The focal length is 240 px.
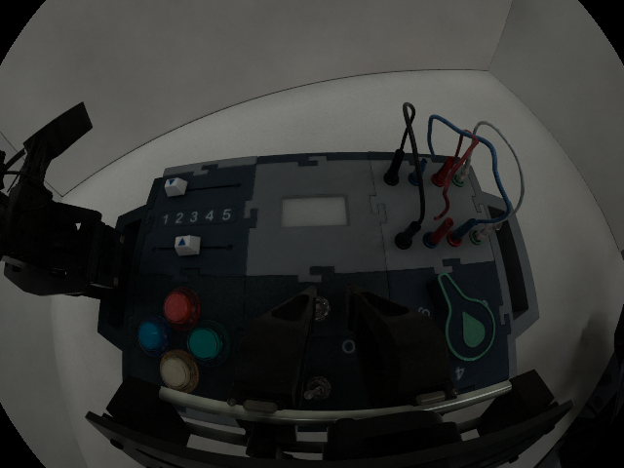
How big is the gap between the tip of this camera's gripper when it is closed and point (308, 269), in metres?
0.033

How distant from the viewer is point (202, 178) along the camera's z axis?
20.2 centimetres

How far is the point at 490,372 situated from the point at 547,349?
0.679 ft

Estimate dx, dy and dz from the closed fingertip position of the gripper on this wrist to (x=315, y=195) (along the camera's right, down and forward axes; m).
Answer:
(-0.008, -0.070, 0.050)

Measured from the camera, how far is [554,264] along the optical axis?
0.241m

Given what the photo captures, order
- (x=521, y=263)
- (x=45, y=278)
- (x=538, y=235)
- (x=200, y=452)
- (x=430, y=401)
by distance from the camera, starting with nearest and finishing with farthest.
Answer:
(x=200, y=452) → (x=430, y=401) → (x=45, y=278) → (x=521, y=263) → (x=538, y=235)

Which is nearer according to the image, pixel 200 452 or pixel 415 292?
pixel 200 452

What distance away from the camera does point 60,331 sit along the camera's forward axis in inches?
8.53

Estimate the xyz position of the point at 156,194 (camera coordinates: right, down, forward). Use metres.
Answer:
(-0.148, -0.038, 0.199)

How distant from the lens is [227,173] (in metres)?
0.202

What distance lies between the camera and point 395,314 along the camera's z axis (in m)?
0.099

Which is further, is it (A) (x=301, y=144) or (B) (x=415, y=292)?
(A) (x=301, y=144)

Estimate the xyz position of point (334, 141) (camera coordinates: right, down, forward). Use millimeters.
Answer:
(32, -130, 327)

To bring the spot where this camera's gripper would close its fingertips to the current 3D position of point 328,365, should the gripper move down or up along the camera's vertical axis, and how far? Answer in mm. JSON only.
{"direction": "down", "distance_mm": 44}

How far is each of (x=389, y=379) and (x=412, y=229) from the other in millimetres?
104

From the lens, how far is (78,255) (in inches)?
3.48

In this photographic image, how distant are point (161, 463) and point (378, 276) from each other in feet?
0.518

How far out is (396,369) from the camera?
66 millimetres

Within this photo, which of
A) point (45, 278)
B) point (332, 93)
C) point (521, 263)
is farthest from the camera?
point (332, 93)

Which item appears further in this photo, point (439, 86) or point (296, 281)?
point (439, 86)

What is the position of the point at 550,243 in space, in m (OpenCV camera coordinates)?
(0.377, 0.015, 0.255)

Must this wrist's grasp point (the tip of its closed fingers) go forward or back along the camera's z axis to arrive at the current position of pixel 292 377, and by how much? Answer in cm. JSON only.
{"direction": "back", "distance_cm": 7.2}

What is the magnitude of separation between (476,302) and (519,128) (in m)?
0.490

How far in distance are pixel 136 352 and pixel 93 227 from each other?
110 millimetres

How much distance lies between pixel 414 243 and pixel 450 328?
0.069 metres

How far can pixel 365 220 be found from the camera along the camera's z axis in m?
0.180

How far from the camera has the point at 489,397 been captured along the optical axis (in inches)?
2.09
